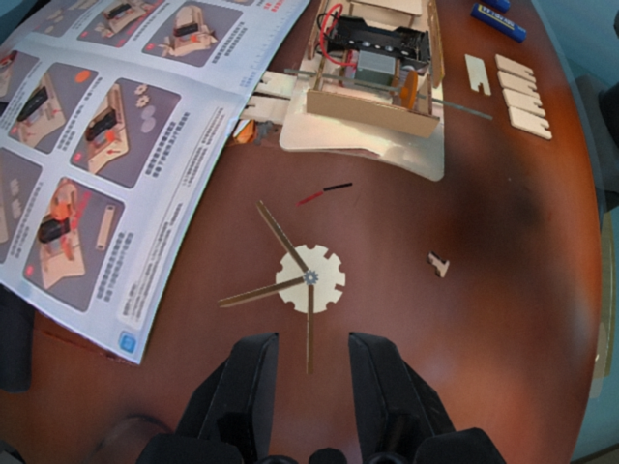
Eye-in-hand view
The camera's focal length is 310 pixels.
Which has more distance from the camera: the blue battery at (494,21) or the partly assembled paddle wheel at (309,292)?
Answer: blue battery
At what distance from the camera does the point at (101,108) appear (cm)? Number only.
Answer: 12.7
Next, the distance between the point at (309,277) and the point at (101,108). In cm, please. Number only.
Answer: 13.9
